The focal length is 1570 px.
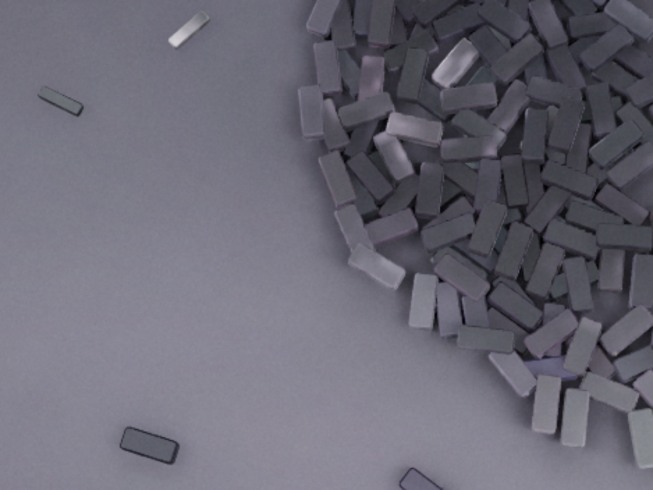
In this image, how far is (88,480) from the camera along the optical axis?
0.829 ft

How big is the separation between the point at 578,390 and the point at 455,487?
0.025m

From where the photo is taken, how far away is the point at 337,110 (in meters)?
0.263

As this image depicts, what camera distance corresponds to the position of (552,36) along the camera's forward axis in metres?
0.258

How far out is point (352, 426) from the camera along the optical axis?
0.250 m

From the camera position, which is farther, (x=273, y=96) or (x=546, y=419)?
(x=273, y=96)

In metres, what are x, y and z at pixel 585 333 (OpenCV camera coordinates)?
(0.040, 0.014, 0.245)

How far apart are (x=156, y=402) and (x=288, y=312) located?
2.6 cm

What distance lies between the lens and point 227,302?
0.844ft

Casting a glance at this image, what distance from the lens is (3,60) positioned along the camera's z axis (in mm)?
272

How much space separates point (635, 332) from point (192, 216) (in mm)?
75

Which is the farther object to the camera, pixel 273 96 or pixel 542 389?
pixel 273 96

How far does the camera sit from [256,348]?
0.836 feet

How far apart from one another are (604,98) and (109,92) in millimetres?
83

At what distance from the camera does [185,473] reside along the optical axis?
25.1 cm

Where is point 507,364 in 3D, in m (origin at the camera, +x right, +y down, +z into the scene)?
(0.028, 0.019, 0.246)

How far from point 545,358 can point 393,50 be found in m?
0.057

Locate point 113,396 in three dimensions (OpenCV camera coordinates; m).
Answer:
(-0.034, 0.024, 0.256)

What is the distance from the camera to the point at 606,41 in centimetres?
25.7
